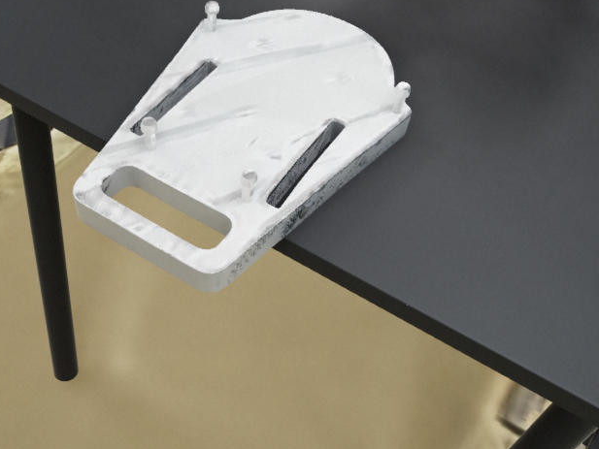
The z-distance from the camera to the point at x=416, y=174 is 19.4 inches.
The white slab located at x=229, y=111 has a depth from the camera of 18.9 inches.
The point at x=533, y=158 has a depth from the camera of 20.3 inches.
